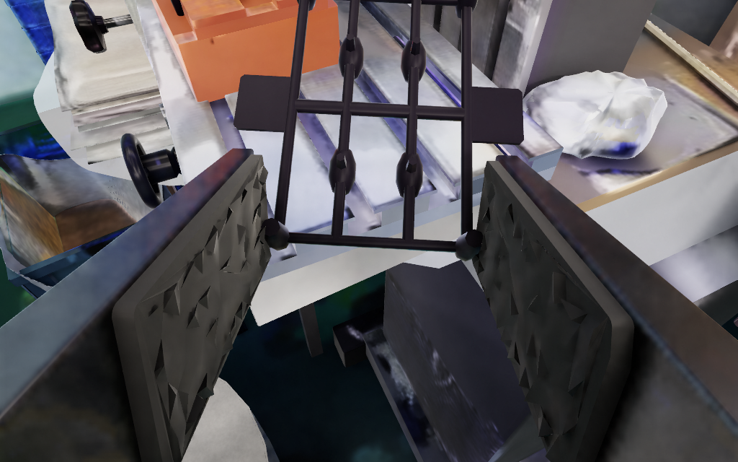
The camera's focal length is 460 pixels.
sideways offset the crumpled white rag vs gripper
Tell me briefly.
Just about 0.128 m to the right.

Q: how far are the fingertips from the black round handwheel @ x=153, y=163? Tell me briefly.
Approximately 0.220 m.

How far do I need to slide sideways to line up with the wooden stick? Answer in a sentence.
That's 0.246 m to the right.

I need the approach-axis distance from the fingertips to the crumpled white rag. Answer in a sentence.
I'd say 0.191 m.

